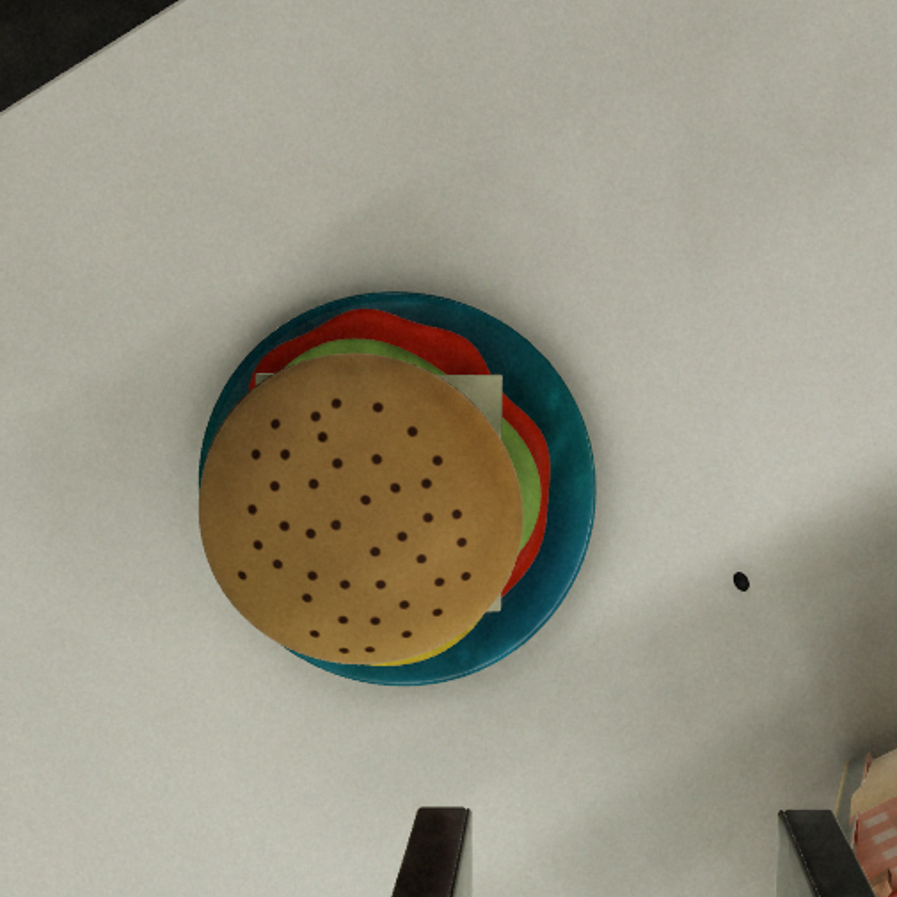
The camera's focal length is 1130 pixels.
The toy hamburger near (368, 521) — how far ahead of the fingertips along the approach axis (cm)? Leave out the unit.
Answer: 7.7
How far are the tips of the gripper jaws from pixel (889, 82) (cm)? Leave out the unit.
Answer: 20.8
Shift needed to aim at the toy hamburger near (368, 521), excluding any forward motion (cm)? Leave out the unit. Use signs: + is right and up.
Answer: (-4.7, 3.2)
How much do the fingers need to go left or right to get in line with pixel (125, 485) (cm)? Leave out the unit. Use signs: + is right.
Answer: -12.2
Need the vertical delta between the gripper's pointing axis and pixel (125, 485) in gripper coordinates. (Unit: cm) Leave out the unit. Use signs: + is up.
Answer: 2.8
How far in front of the tool tip does pixel (125, 485) sit along the approach axis, ignoring sideways offset (cm)? Leave out the unit.
Answer: 14.5
